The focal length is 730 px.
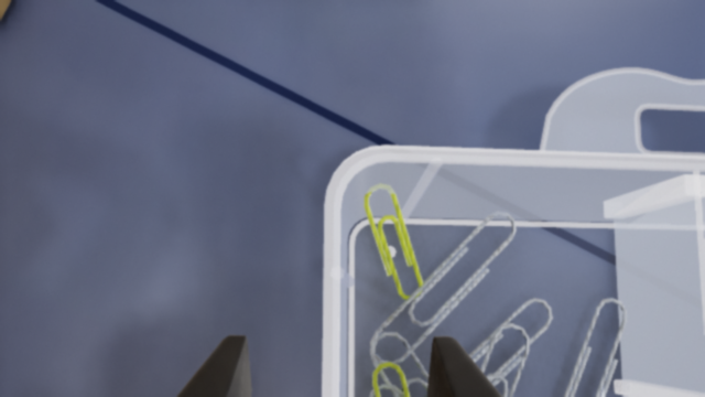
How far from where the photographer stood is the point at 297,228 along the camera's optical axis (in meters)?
0.171

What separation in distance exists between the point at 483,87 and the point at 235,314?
83 millimetres

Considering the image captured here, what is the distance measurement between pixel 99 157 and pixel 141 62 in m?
0.025

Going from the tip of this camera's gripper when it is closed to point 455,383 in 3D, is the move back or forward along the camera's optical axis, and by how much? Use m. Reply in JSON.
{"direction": "back", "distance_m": 0.020}

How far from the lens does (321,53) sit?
0.585 ft

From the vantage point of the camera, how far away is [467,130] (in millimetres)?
180

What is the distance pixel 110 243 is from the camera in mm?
164

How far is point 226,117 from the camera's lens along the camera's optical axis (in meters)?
0.172

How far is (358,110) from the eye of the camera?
0.177 meters

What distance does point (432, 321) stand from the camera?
0.166 meters

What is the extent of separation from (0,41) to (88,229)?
0.049 m

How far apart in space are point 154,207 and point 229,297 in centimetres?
2.7

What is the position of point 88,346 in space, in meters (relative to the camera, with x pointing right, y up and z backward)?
(-0.058, -0.033, -0.160)

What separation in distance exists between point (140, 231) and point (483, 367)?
8.4 cm

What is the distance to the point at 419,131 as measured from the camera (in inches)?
7.03

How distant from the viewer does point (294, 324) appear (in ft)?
0.548

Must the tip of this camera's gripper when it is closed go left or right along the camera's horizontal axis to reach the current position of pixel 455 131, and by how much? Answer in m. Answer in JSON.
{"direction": "right", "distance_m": 0.027}

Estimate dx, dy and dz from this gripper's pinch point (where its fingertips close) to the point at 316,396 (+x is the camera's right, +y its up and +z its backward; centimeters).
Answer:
(-0.6, -2.0, -5.5)

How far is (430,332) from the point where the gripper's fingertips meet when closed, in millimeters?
59

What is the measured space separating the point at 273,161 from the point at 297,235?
0.019m

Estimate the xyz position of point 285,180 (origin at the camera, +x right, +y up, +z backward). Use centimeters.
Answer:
(-1.6, 0.4, -17.2)

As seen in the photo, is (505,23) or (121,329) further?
(505,23)

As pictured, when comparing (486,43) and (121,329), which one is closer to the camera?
(121,329)

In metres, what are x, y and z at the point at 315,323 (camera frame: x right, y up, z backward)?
(-0.009, -0.029, -0.168)
